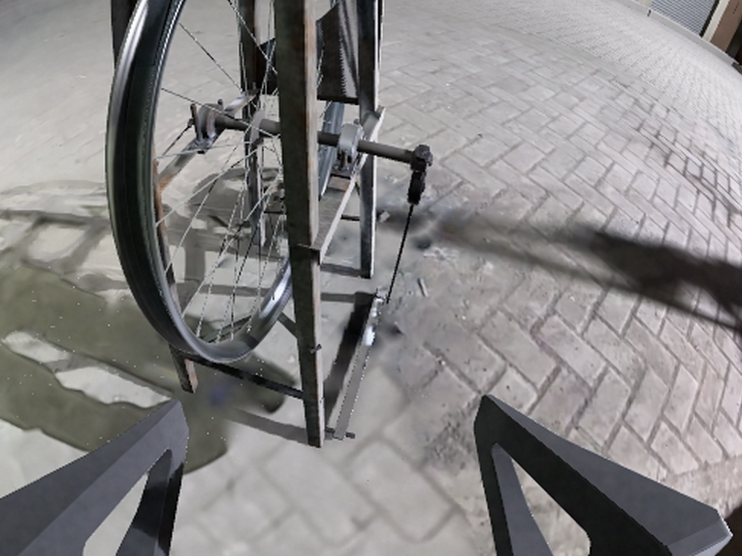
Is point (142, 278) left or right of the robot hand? left
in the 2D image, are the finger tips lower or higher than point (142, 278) Lower
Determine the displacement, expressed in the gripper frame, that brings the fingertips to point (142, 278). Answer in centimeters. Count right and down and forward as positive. -15.3, 4.4, 20.0
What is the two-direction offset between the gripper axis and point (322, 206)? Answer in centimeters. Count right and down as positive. -0.5, 3.2
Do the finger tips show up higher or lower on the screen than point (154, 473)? Higher
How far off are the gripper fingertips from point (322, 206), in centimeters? 35.9
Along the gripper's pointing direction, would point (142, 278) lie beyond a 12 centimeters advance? Yep
